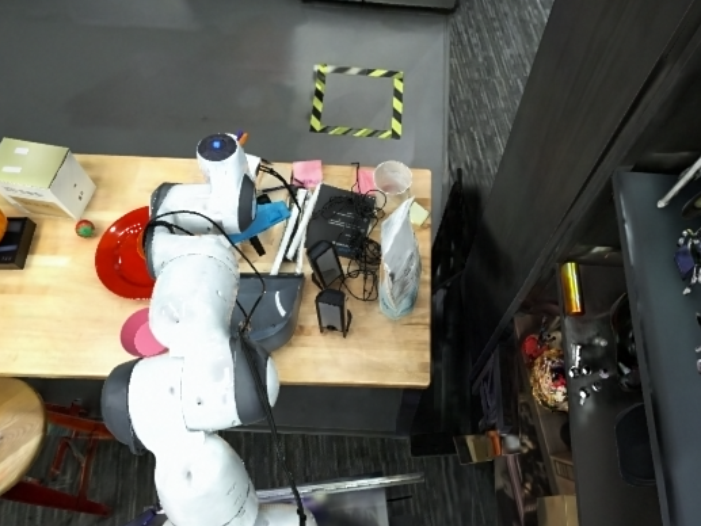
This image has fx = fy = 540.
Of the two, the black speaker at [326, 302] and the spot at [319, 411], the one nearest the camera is the black speaker at [326, 302].
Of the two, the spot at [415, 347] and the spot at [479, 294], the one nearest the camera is the spot at [415, 347].
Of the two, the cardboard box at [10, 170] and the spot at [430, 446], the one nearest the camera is the cardboard box at [10, 170].
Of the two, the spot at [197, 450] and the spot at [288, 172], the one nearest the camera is the spot at [197, 450].
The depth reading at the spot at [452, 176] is 2.7 metres.
